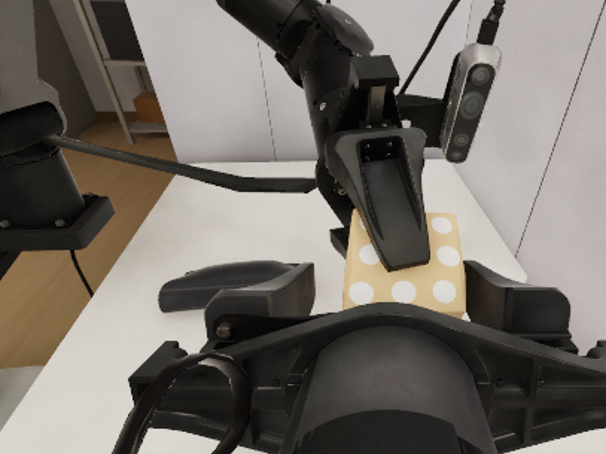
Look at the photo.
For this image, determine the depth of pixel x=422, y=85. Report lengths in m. 0.685
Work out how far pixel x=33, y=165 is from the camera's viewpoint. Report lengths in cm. 50.4
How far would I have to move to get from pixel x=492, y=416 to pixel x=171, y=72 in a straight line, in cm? 76.7
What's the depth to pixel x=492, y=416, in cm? 10.8
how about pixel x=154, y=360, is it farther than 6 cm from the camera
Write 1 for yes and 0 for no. 1
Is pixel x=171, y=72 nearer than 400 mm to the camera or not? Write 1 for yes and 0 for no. 0
